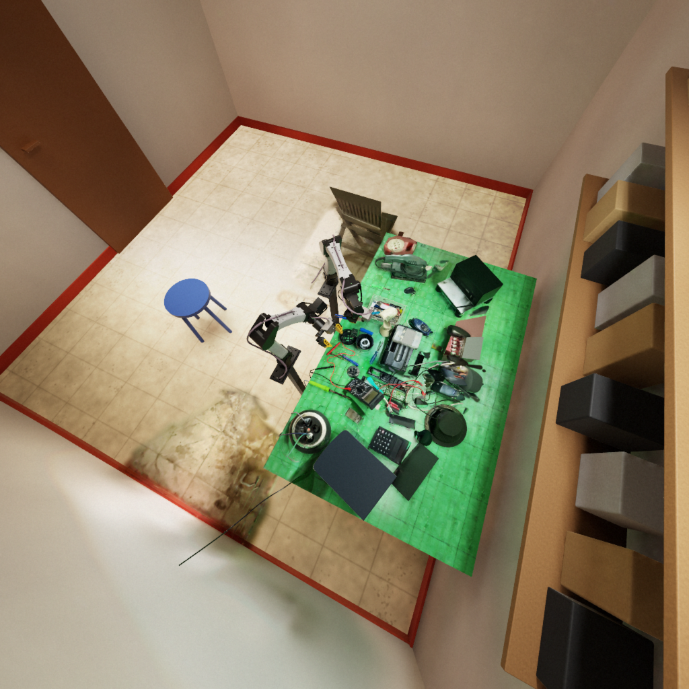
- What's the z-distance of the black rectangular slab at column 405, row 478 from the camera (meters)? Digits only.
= 1.27
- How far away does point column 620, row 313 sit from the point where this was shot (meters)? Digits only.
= 0.82
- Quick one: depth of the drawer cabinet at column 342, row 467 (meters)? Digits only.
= 1.09
